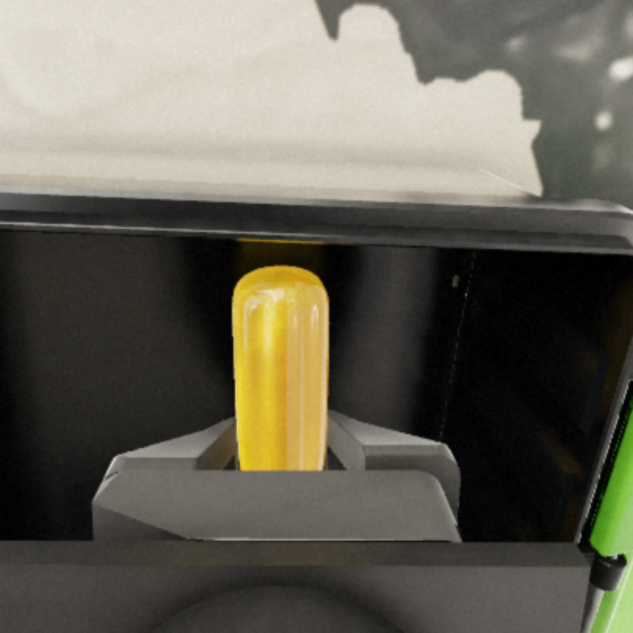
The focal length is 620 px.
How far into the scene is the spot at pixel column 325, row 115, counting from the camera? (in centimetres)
17.8 centimetres
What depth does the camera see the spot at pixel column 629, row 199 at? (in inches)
7.7 inches
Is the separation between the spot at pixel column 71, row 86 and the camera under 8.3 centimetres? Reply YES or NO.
NO
